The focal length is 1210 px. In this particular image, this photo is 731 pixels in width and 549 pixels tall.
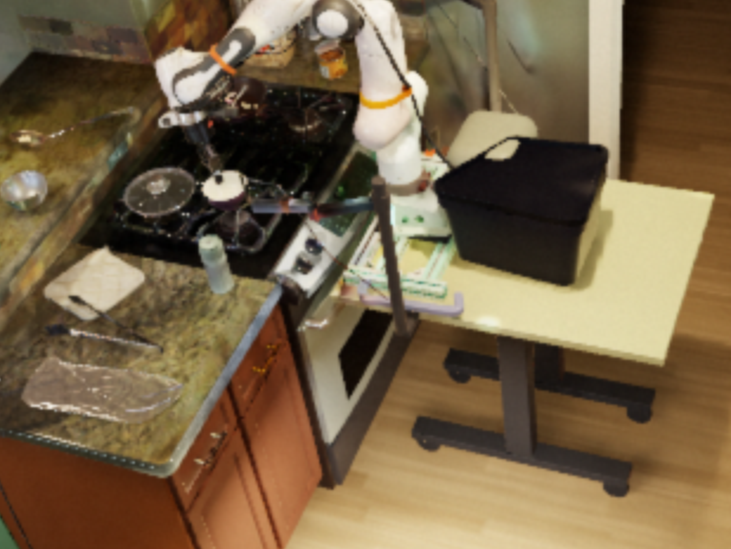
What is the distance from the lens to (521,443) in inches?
137.64

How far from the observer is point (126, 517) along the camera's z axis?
290.4 cm

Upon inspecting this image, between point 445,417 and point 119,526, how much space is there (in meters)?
1.233

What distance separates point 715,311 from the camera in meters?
4.010

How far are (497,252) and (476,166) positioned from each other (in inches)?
8.67

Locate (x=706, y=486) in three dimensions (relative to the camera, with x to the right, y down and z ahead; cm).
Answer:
(99.1, 61.6, 351.5)

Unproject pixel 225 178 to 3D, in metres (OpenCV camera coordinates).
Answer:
(-0.360, -0.247, 3.149)

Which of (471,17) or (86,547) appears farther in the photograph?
(471,17)

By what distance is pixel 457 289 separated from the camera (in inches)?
120.88

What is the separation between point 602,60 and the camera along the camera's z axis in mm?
3537

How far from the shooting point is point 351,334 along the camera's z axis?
3458mm

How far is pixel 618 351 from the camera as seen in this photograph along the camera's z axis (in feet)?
9.355

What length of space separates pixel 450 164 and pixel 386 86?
0.304 meters

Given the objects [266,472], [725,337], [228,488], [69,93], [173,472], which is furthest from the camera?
[725,337]

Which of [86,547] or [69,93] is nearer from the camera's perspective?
[86,547]

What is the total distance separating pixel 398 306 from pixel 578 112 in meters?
1.137

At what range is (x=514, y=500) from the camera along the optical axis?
3.565 m
